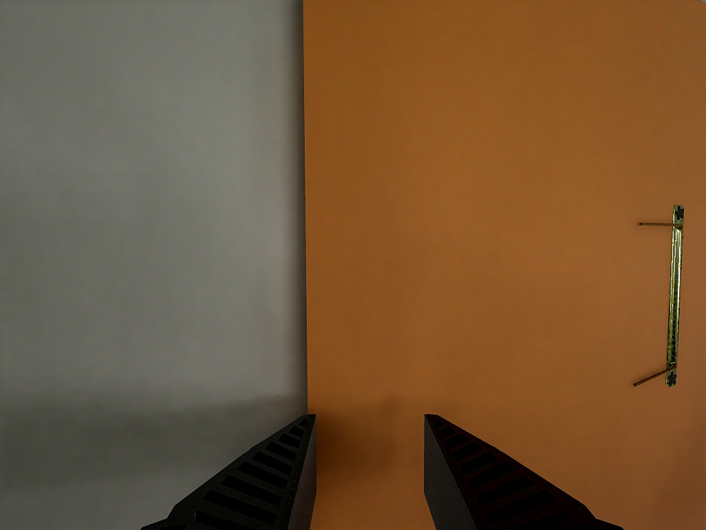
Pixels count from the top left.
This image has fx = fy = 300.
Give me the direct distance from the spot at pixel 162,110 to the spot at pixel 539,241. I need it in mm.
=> Approx. 162 millimeters
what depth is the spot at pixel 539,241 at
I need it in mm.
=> Approx. 138 millimeters
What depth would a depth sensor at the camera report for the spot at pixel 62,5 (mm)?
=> Approx. 96 millimeters
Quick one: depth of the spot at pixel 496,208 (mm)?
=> Approx. 129 millimeters
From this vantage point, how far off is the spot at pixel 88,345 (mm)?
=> Approx. 101 millimeters
